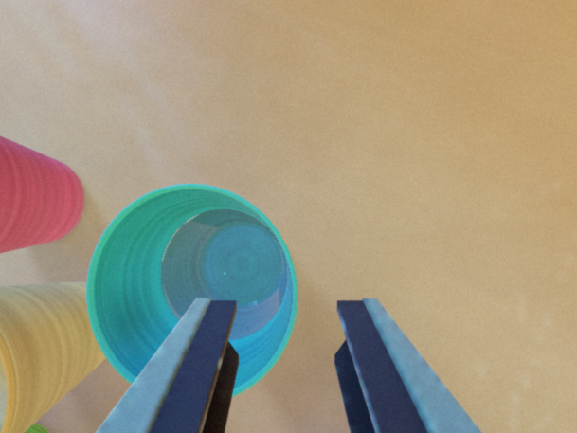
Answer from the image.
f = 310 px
How far off is the point at (495, 284) from whoever took this picture?
(A) 0.178 metres
(B) 0.101 metres
A
Which is farther away in this picture, the point at (156, 60) or the point at (210, 343)?
(A) the point at (210, 343)
(B) the point at (156, 60)
B
What distance is the point at (56, 133) from the camera at?
(A) 0.459 metres
(B) 0.306 metres
(C) 0.205 metres
C
Looking at this photo, what's the depth of the point at (430, 168)?
(A) 0.785 metres
(B) 0.379 metres
(C) 0.183 metres
(D) 0.088 metres
C
